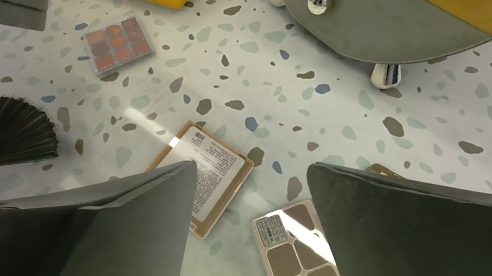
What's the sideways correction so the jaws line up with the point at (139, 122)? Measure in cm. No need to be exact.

10 cm left

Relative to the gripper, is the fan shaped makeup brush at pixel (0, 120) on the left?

Yes

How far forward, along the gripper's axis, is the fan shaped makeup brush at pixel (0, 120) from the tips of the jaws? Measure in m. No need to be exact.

0.07 m

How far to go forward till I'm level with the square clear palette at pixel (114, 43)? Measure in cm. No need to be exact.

18 cm

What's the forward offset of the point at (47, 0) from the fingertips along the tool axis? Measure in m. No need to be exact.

0.08 m

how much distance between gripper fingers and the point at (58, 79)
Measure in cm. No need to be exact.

26 cm

